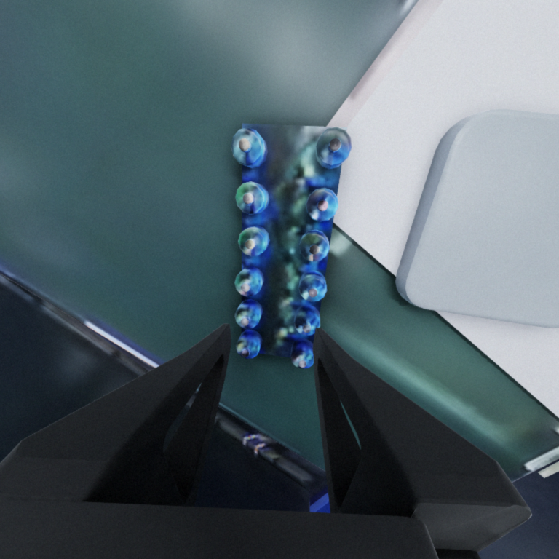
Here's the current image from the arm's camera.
(1) I want to know how far point [335, 21] is from the camera. A rough figure will do.
Solution: 12 cm
(2) From where this photo was taken, how far away is point [255, 34]? A rough figure will do.
Solution: 13 cm
(3) Does point [314, 172] fall at a range of less than 8.2 cm from the camera? Answer yes or no.
Solution: no
(4) Estimate depth: point [36, 280]. A rough figure will do.
Solution: 20 cm
(5) Point [111, 362] and point [512, 164]: which of them is farther from the lens?
Solution: point [111, 362]
(6) Let me check the distance from point [111, 362] to point [314, 172]. A rough figure will do.
Solution: 29 cm
(7) Let me check the distance from point [255, 34] to point [453, 352]. A rough figure will do.
Solution: 26 cm
